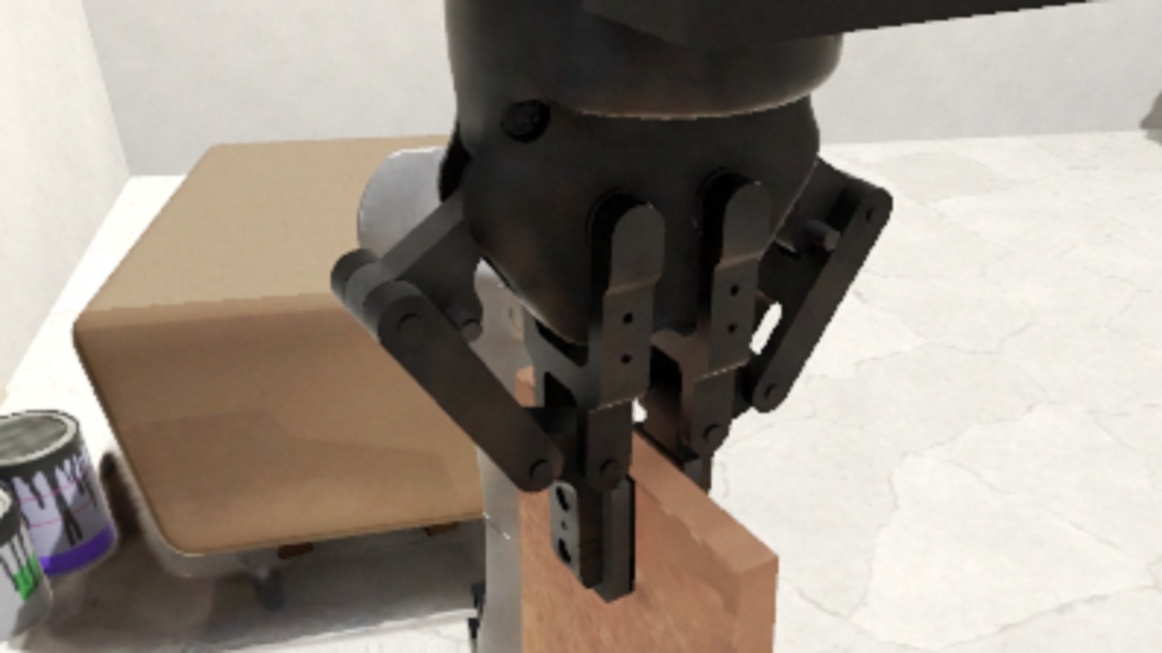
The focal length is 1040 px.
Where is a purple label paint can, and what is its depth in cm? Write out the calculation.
Pixel: (68, 525)
Endpoints: (6, 416), (82, 567)
Size in pixels = √((82 - 6)² + (567 - 416)²) = 169 px
Real size ≈ 26.6 cm
Distance = focal length × real size / size in pixels = 1040 × 26.6 / 169 = 163.7 cm
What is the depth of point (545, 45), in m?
0.169
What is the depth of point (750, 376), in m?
0.252
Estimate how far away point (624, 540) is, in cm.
25.2
